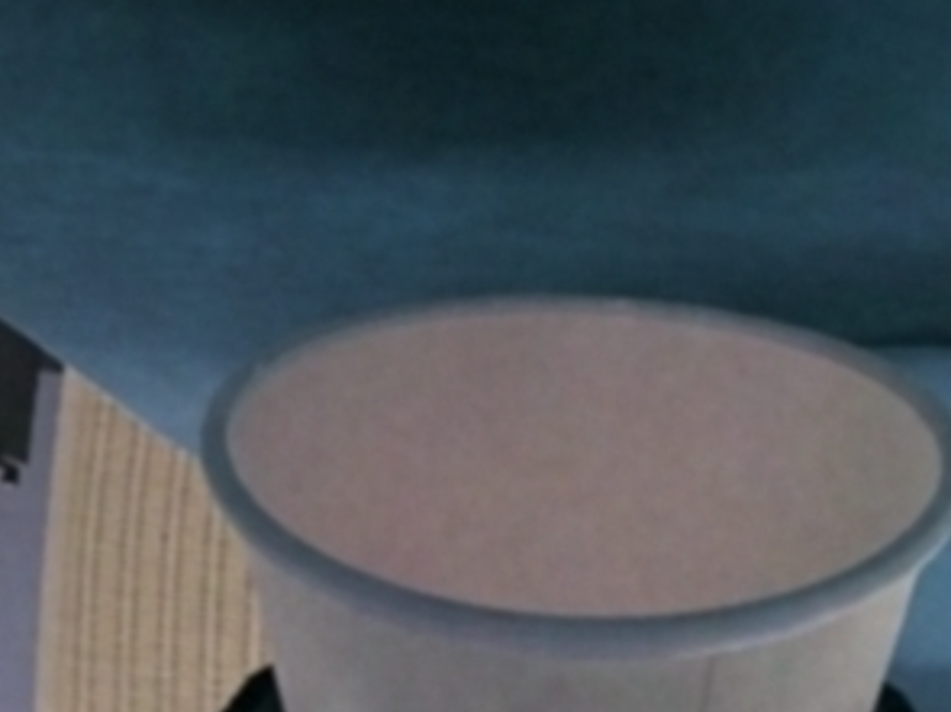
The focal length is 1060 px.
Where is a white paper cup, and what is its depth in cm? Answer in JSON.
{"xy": [549, 587], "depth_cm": 14.4}
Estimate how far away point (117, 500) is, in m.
1.392
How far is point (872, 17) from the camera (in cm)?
10.2
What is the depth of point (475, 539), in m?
0.139
